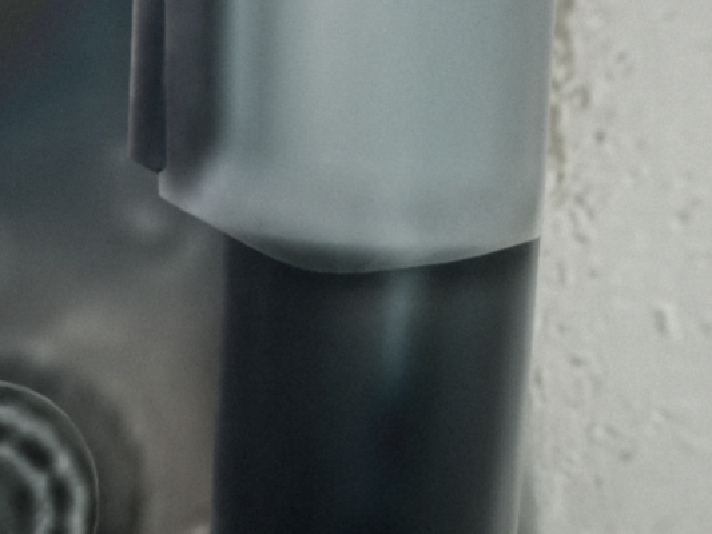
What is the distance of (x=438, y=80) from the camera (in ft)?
0.202

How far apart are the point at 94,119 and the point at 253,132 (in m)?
0.066

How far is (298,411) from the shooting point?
0.238ft

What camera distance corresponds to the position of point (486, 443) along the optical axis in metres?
0.075

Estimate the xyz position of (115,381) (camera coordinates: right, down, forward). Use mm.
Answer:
(-32, 15, 127)

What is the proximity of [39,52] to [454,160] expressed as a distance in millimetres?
73

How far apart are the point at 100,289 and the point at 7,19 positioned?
3.5 centimetres

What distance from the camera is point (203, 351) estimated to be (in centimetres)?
13.2

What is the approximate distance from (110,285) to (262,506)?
0.058 meters

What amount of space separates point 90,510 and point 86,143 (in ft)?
0.149

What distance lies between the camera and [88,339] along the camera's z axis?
0.408 feet

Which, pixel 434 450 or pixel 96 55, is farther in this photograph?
pixel 96 55

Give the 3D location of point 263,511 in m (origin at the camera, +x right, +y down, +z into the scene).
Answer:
(-0.007, 0.019, 0.075)

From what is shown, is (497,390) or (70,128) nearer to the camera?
(497,390)

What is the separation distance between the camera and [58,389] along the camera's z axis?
123 mm

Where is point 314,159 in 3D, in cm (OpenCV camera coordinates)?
(-0.3, -0.7, 6.1)

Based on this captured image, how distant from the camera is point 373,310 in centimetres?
7.0

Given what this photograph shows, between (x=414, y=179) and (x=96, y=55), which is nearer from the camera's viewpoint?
(x=414, y=179)

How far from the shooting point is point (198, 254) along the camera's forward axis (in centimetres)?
13.0

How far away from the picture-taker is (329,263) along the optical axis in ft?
0.222
